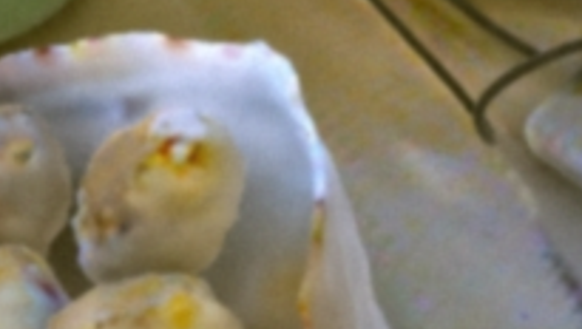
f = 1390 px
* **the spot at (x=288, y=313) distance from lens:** 30.2 cm
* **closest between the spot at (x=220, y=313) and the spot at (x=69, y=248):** the spot at (x=220, y=313)
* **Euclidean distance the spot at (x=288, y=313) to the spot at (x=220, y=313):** 2.6 cm
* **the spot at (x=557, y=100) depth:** 40.7 cm
